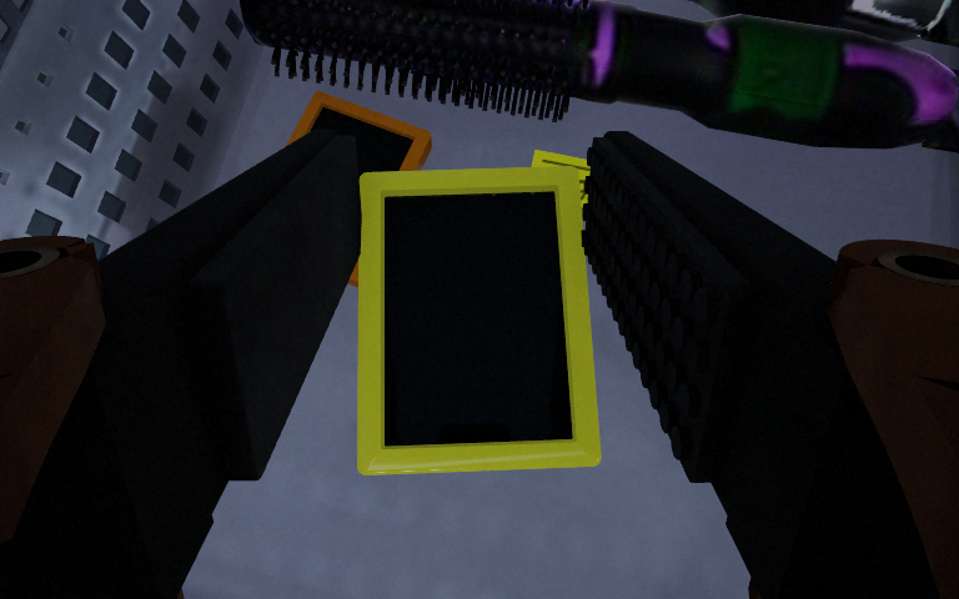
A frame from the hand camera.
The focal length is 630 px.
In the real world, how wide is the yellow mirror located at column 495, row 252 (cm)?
4.0 centimetres
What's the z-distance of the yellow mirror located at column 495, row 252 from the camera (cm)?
11.1 centimetres
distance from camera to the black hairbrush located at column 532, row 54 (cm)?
18.2 centimetres
